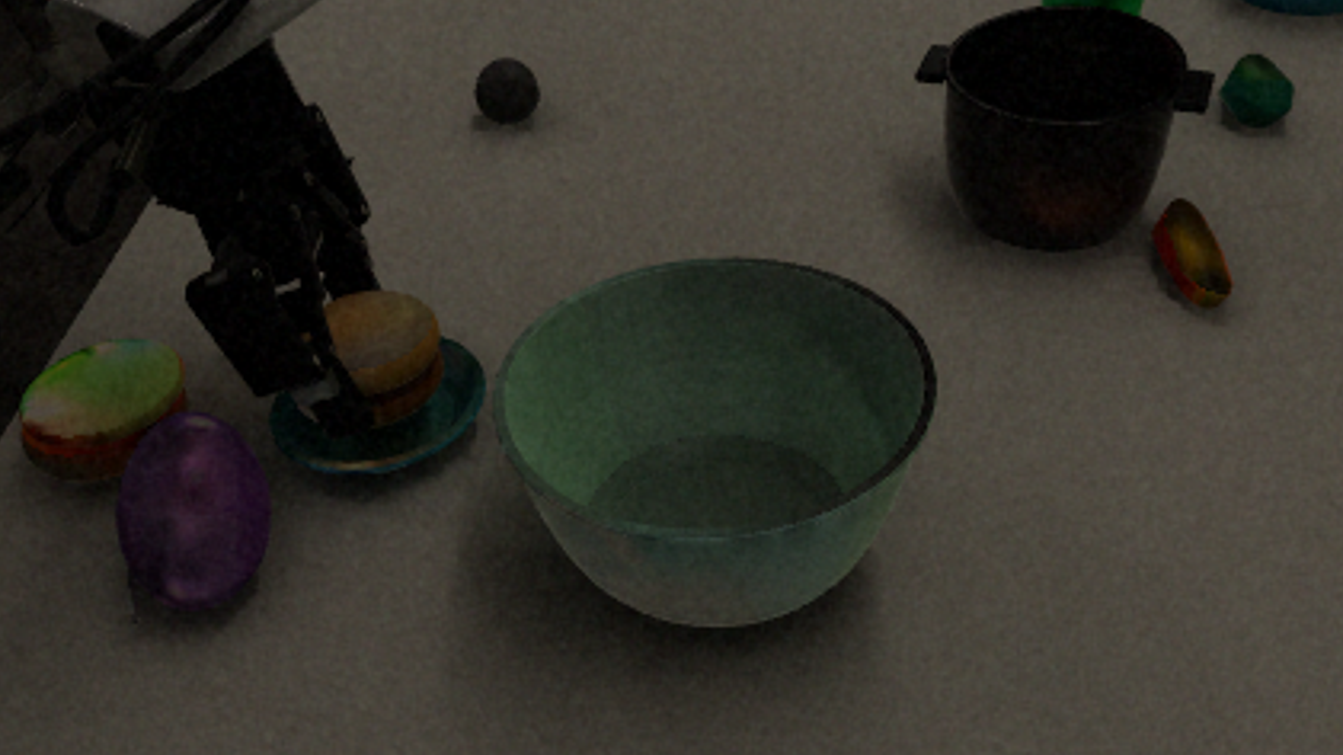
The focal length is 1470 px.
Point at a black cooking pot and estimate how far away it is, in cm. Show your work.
Position in the image: (1047, 142)
Opposite edges: (946, 162), (1214, 78)
Size in pixels = √((1214 - 946)² + (162 - 78)²) = 281 px
Actual size ≈ 13.0 cm
Depth = focal length · actual size / size in pixels = 1470 · 13.0 / 281 = 68.0 cm
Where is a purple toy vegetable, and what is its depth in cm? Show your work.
Position in the image: (171, 548)
Opposite edges: (178, 413), (208, 607)
Size in pixels = √((208 - 178)² + (607 - 413)²) = 196 px
Actual size ≈ 7.7 cm
Depth = focal length · actual size / size in pixels = 1470 · 7.7 / 196 = 57.8 cm
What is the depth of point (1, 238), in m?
2.41
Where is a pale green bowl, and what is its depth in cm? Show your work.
Position in the image: (711, 500)
Opposite edges: (521, 333), (888, 517)
Size in pixels = √((888 - 521)² + (517 - 333)²) = 411 px
Actual size ≈ 16.0 cm
Depth = focal length · actual size / size in pixels = 1470 · 16.0 / 411 = 57.2 cm
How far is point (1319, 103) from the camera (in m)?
0.83
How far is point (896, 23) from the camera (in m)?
0.96
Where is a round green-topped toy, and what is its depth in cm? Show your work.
Position in the image: (94, 404)
Opposite edges: (19, 421), (185, 365)
Size in pixels = √((185 - 19)² + (421 - 365)²) = 175 px
Actual size ≈ 7.5 cm
Depth = focal length · actual size / size in pixels = 1470 · 7.5 / 175 = 63.0 cm
